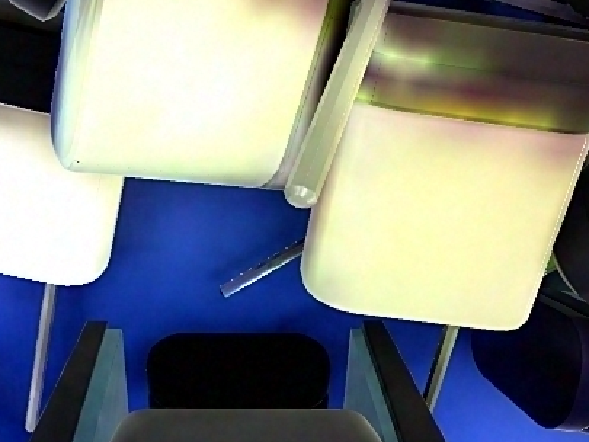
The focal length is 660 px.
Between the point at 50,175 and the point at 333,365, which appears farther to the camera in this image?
the point at 333,365

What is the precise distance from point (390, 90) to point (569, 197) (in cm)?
3.4

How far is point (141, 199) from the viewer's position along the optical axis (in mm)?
135

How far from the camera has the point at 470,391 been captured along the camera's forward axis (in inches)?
6.46

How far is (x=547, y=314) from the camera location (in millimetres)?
127

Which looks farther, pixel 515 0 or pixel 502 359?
pixel 502 359

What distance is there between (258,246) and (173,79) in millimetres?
56

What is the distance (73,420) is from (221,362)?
0.043 m

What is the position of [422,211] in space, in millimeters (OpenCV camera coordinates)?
(19, -1, 102)

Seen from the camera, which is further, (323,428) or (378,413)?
(378,413)

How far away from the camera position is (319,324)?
152 mm

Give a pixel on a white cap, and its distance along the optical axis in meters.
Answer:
(426, 179), 0.100 meters

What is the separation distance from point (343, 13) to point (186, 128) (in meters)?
0.030

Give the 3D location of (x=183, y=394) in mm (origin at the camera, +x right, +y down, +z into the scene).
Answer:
(-23, 35, 133)

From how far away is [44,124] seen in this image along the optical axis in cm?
10.7

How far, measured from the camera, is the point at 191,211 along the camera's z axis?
0.138 meters

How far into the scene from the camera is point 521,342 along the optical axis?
5.29 inches

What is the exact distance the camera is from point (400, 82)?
0.095 m
